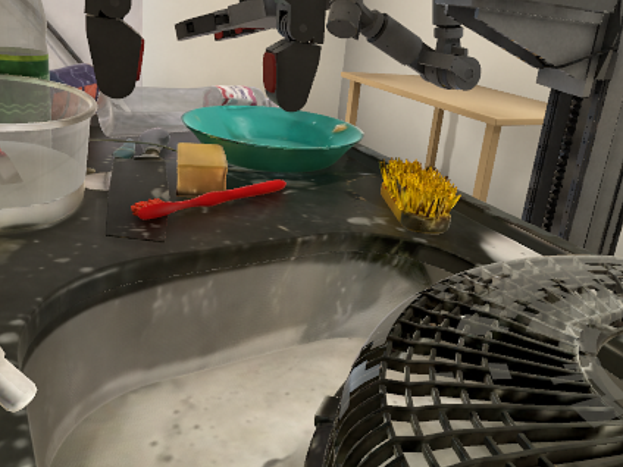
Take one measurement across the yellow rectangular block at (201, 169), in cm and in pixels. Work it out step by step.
Actual size ≈ 4.5 cm
Edge pixels: (178, 169), (227, 169)
Size in pixels = 227 − 178 = 49 px
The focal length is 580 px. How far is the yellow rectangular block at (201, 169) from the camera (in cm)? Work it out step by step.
Distance = focal length × actual size ÷ size in pixels = 580 × 4.5 ÷ 49 = 53.3 cm
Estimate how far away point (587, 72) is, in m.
0.875
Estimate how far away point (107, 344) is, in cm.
41.5
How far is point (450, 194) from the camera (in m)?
0.529
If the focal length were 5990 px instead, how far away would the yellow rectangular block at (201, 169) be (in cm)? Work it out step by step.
Distance = focal length × actual size ÷ size in pixels = 5990 × 4.5 ÷ 49 = 550.1 cm
